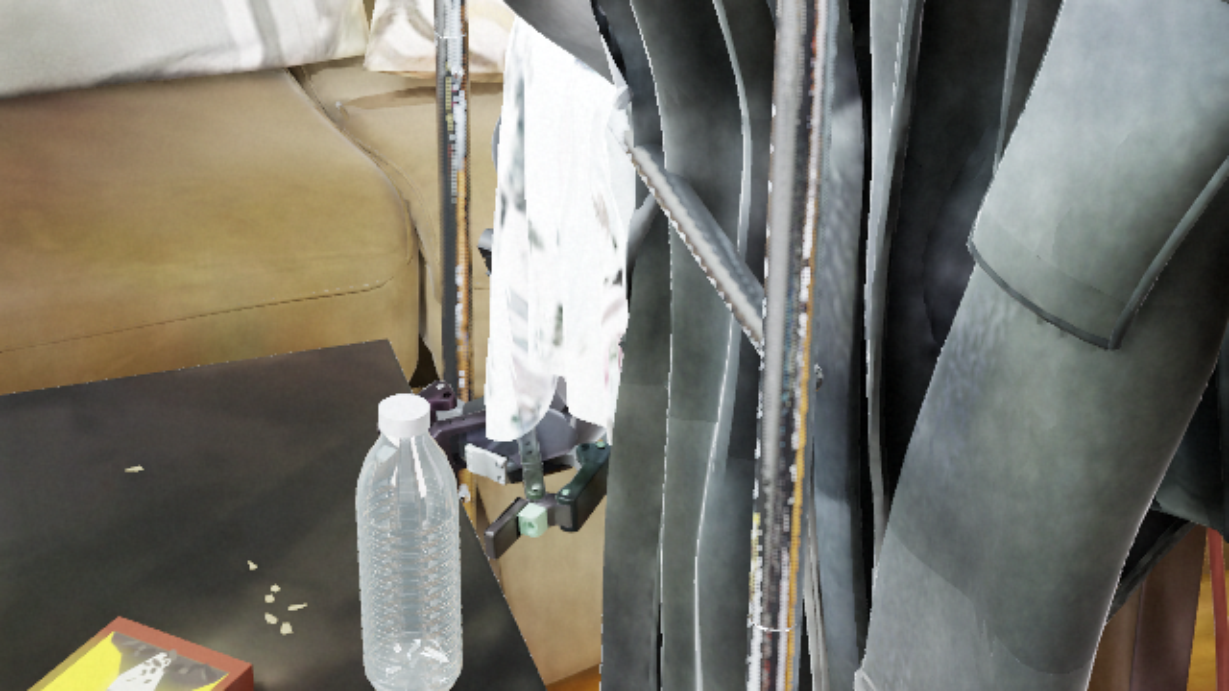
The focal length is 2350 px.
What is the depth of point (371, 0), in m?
2.469
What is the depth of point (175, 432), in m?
1.709
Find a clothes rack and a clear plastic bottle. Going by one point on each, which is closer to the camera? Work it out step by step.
Clothes rack: pixel (794, 162), depth ≈ 91.6 cm
Clear plastic bottle: pixel (406, 475), depth ≈ 135.8 cm
Depths: 91.6 < 135.8
Closer: clothes rack
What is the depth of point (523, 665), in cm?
147.7
